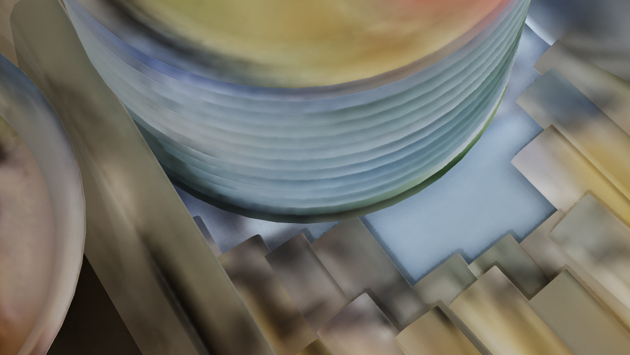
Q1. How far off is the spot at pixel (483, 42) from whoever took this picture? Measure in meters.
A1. 0.303 meters

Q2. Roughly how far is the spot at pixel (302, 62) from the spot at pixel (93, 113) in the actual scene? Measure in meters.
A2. 0.078 meters

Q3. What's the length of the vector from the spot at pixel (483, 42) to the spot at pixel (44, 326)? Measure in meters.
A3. 0.129 meters

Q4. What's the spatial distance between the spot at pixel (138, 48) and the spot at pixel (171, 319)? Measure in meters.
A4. 0.086 meters

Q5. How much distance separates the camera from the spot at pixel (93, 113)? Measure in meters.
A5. 0.337 meters

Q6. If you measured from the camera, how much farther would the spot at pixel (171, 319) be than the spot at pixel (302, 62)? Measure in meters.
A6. 0.056 meters

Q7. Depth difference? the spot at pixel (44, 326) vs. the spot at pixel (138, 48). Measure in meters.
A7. 0.044 meters

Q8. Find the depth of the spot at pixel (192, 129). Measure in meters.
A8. 0.320 meters

